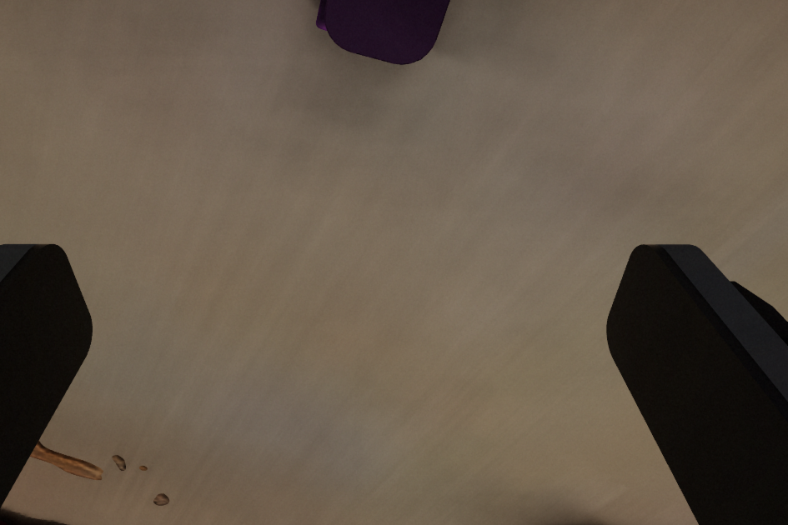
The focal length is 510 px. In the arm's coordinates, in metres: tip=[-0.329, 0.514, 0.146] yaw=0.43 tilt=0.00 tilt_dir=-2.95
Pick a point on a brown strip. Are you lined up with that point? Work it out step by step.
Brown strip: at (79, 465)
Going straight down, the gripper lands at: (355, 75)
Offset right in the picture ≈ -0.155 m
Offset up in the picture ≈ -0.225 m
Picture right, in the arm's axes = (cos(yaw), sin(yaw)) = (cos(0.43), sin(0.43)) = (0.909, 0.417)
Picture up, in the arm's axes = (-sin(yaw), cos(yaw)) = (-0.417, 0.909)
Move = offset right × picture right + offset up × picture up = -0.155 × (0.909, 0.417) + (-0.225) × (-0.417, 0.909) = (-0.047, -0.269) m
New position = tip + move = (-0.329, 0.514) + (-0.047, -0.269) = (-0.376, 0.245) m
Distance to move = √((-0.047)² + (-0.269)²) = 0.273 m
Lined up (within 0.02 m)? 0.273 ≥ 0.02, so no
